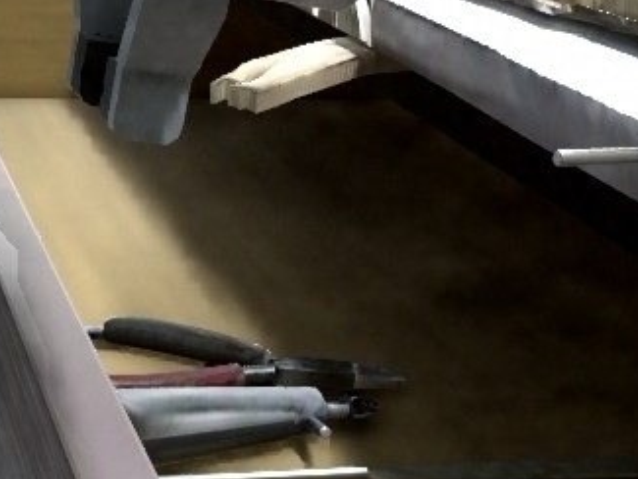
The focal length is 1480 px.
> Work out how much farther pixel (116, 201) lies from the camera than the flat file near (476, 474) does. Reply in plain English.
The depth of pixel (116, 201) minus the depth of the flat file near (476, 474) comes out to 28.6 cm.
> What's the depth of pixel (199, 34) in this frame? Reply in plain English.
The range from the camera to pixel (199, 34) is 35.1 cm.
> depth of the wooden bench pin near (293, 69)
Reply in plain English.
The z-distance from the camera to the wooden bench pin near (293, 69) is 61.4 cm.
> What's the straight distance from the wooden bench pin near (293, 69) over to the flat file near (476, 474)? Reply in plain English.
A string stretched from the wooden bench pin near (293, 69) to the flat file near (476, 474) would measure 18.8 cm.
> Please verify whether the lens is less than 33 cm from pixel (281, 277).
no
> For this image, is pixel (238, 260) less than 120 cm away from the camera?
yes
